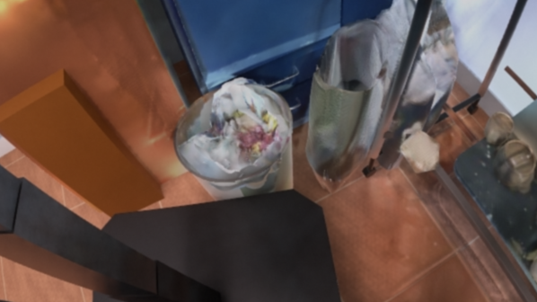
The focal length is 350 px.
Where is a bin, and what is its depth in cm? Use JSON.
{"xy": [232, 163], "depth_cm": 86.7}
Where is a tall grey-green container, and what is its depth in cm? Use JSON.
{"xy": [339, 129], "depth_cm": 74.2}
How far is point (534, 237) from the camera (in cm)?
61.3
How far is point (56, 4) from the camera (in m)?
0.563
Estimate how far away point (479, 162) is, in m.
0.733
